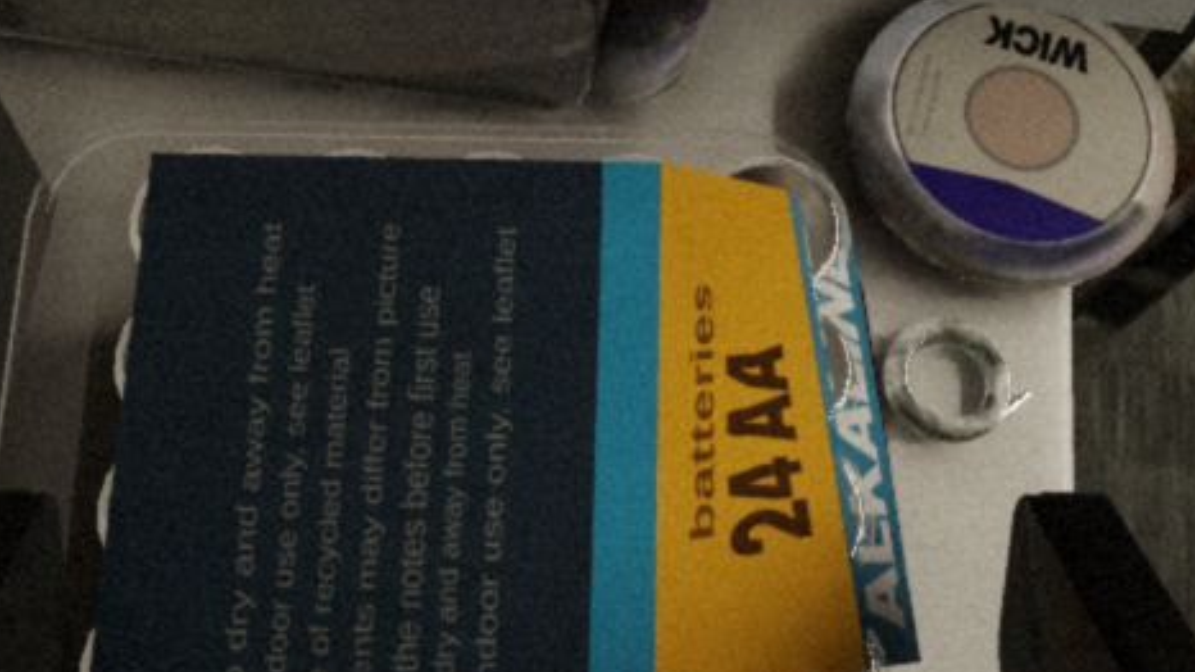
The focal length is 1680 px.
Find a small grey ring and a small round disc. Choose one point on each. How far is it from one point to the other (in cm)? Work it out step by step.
Small grey ring: at (986, 411), depth ≈ 21.1 cm
Small round disc: at (947, 132), depth ≈ 21.9 cm
Offset in the image plane ≈ 3.5 cm
Depth offset = 21.9 - 21.1 = 0.8 cm
Total distance = sqrt(offset in the image plane^2 + depth offset^2) = sqrt(3.5^2 + 0.8^2) = 3.6 cm
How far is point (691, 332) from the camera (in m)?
0.163
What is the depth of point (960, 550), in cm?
20.7
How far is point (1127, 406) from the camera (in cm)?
162.7
